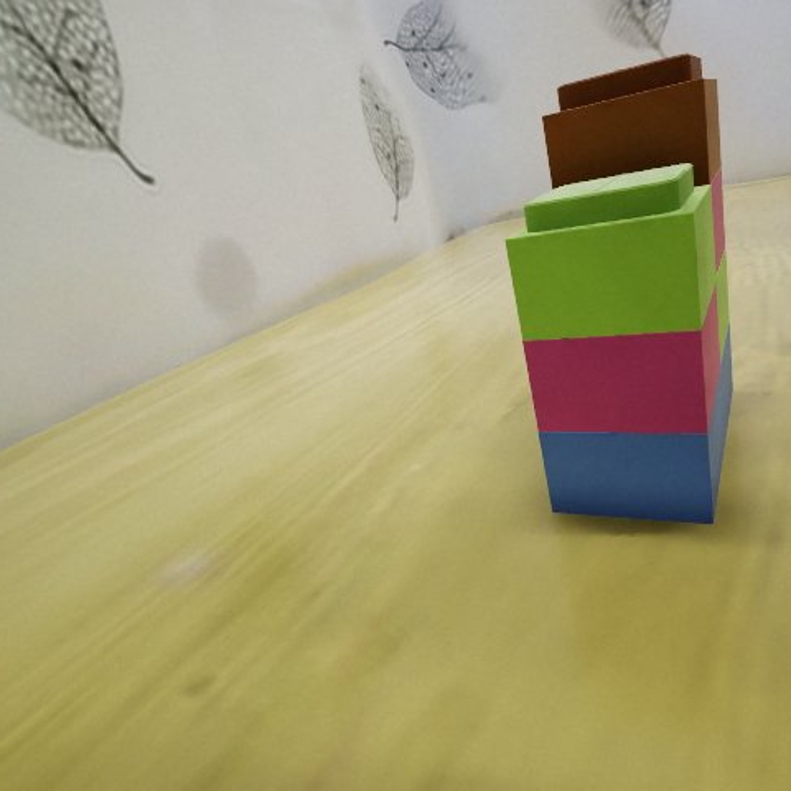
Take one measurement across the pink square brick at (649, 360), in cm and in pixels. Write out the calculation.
True span: about 3.9 cm
Endpoints: (527, 367), (719, 357)
Span in the image = sqrt((719 - 527)^2 + (367 - 357)^2) = 192 px
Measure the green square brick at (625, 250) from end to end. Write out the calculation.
True span: about 4.0 cm
Endpoints: (507, 258), (715, 245)
Span in the image = sqrt((715 - 507)^2 + (258 - 245)^2) = 208 px
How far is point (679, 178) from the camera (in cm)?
10.1
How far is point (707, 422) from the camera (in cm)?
11.0
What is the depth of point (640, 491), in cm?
12.0
